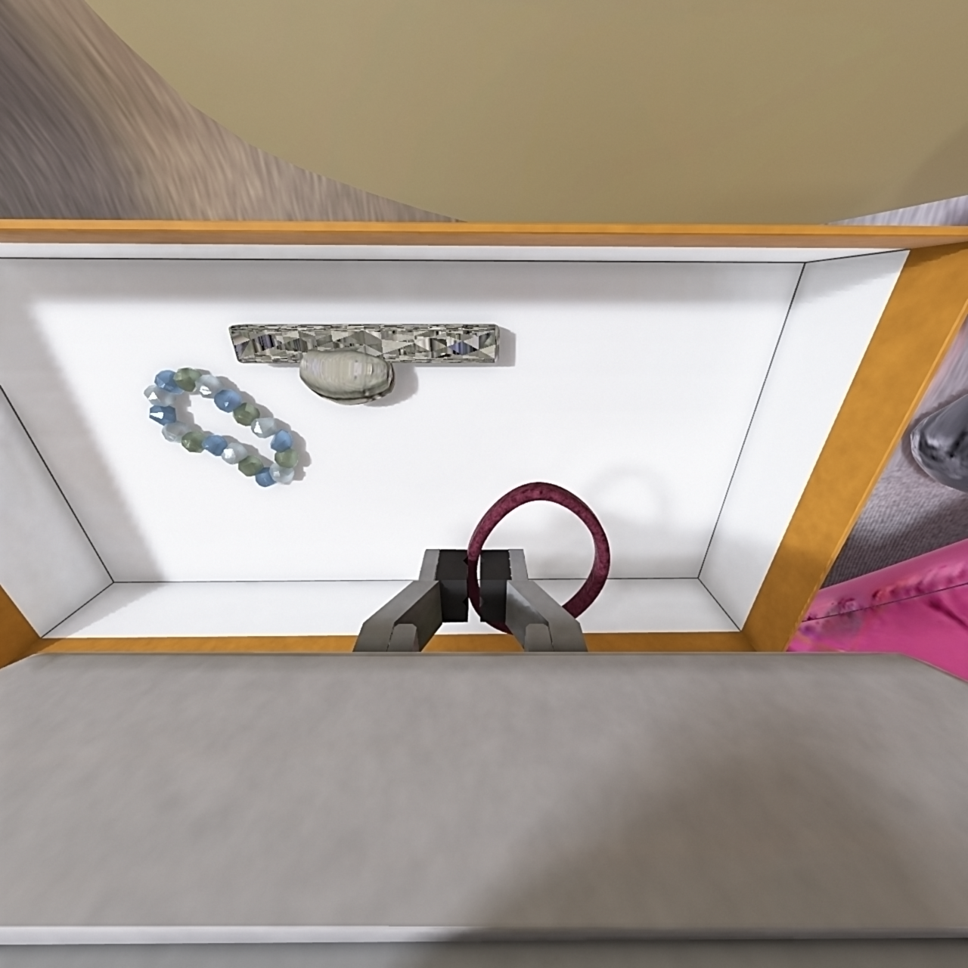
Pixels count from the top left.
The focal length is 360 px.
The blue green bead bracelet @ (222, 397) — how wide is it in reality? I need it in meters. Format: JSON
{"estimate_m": 0.032}
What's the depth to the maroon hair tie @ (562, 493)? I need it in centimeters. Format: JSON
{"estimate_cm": 10.7}
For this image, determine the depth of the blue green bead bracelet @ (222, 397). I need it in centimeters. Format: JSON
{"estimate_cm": 16.2}
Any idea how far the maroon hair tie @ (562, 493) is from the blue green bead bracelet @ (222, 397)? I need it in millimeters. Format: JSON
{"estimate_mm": 156}
